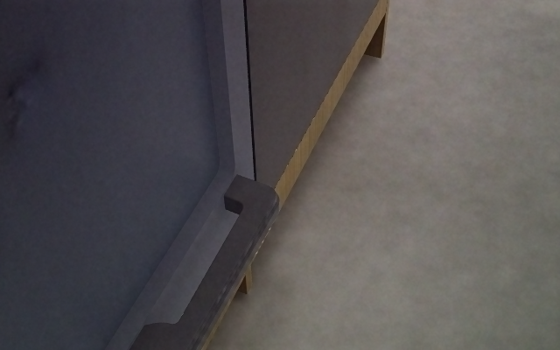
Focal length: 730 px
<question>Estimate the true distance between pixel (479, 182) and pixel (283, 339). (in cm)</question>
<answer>27.5 centimeters</answer>
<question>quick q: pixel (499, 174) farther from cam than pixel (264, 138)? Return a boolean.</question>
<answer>True</answer>
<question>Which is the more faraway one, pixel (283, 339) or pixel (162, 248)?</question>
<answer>Pixel (283, 339)</answer>
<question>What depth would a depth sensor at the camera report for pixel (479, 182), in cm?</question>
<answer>75.8 centimeters</answer>
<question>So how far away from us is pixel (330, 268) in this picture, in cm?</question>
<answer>68.8 centimeters</answer>
